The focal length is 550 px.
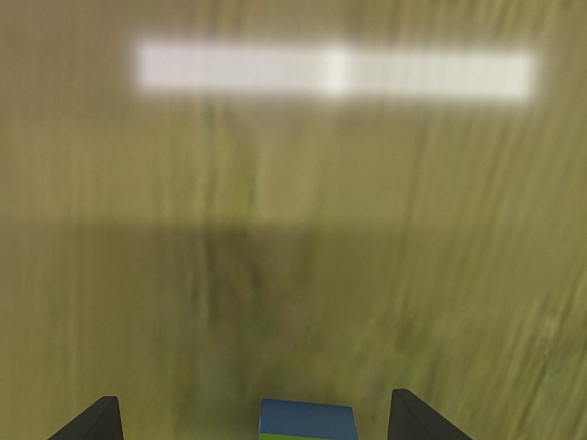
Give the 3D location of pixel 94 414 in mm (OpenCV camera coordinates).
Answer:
(-34, 34, 96)

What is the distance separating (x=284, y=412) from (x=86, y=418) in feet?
0.337

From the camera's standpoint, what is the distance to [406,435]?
9.9cm

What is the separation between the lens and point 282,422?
18.1 cm

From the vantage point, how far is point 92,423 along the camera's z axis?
0.302 feet

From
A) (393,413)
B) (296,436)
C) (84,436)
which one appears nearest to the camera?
(84,436)

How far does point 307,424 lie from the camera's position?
18.1cm

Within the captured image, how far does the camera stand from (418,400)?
102mm

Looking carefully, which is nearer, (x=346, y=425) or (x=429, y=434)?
(x=429, y=434)

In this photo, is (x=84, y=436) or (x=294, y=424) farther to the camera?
(x=294, y=424)

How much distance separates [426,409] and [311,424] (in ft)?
0.304

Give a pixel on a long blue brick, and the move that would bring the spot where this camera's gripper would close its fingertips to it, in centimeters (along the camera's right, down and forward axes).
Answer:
(290, 412), offset (0.6, 2.5, 7.6)

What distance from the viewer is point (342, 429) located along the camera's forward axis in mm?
181

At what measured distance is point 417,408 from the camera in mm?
98

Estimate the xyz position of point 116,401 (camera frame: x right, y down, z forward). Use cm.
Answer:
(-3.4, 3.4, 10.5)

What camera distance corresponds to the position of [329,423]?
18.4cm

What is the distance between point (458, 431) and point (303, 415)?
10.6cm

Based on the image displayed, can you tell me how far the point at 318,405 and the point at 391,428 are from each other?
8.6 cm
